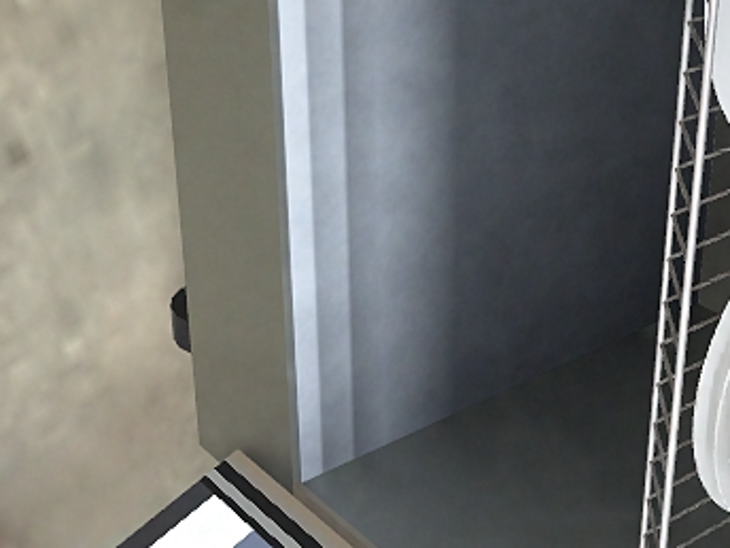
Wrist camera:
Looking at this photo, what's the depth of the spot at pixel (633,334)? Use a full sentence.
From the viewpoint of this photo, the spot at pixel (633,334) is 125.0 cm away.
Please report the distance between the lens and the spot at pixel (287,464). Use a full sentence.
Along the camera's viewing axis, the spot at pixel (287,464) is 107.7 cm out.
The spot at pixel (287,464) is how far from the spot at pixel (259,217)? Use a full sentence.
From the spot at pixel (259,217) to the spot at pixel (287,464) it is 18.9 cm.
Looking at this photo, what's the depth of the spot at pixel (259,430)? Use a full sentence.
Measured from the camera, the spot at pixel (259,430) is 109.7 cm away.
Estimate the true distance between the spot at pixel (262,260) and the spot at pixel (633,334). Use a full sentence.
The Euclidean distance from the spot at pixel (262,260) to the spot at pixel (633,334) measures 37.9 cm.
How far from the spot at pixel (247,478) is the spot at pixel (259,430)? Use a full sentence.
From the spot at pixel (259,430) to the spot at pixel (247,478) it is 4.1 cm.
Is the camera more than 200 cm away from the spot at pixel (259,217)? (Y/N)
N.
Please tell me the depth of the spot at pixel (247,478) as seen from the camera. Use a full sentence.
Along the camera's viewing axis, the spot at pixel (247,478) is 111.2 cm out.
